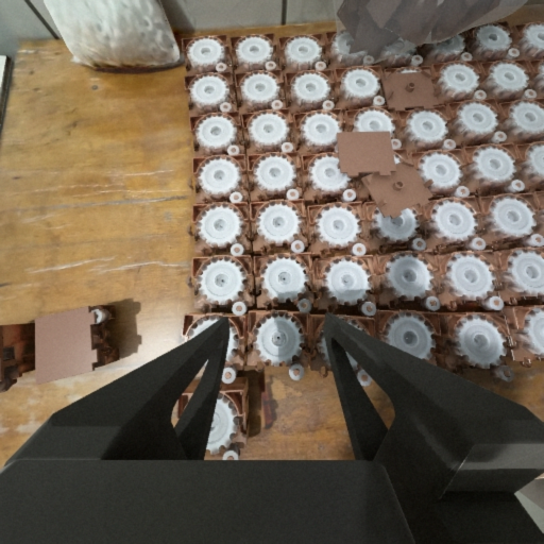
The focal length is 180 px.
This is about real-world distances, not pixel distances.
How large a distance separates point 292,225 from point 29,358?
0.293 metres

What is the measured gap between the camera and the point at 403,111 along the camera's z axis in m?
0.205

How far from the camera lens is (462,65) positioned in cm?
22.0

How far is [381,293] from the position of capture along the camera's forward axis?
0.588ft

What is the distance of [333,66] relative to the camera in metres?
0.230

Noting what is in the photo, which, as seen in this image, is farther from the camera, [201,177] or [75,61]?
[75,61]

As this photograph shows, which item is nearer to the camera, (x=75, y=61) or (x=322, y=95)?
(x=322, y=95)

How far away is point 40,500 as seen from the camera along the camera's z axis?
0.029 metres

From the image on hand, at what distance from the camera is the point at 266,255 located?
177mm

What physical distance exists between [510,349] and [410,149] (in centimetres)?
22.7

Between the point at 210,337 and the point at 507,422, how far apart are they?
86 mm

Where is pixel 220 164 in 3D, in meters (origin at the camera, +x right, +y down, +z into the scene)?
(-0.056, -0.117, 0.196)

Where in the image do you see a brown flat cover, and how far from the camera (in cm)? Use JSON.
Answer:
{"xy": [393, 200], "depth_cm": 18.4}

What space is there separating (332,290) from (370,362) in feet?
0.366

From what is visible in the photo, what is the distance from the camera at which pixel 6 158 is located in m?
0.228

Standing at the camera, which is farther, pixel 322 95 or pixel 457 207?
pixel 322 95

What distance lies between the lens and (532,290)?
17.2 cm

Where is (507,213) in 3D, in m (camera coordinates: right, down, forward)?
(0.241, -0.060, 0.186)
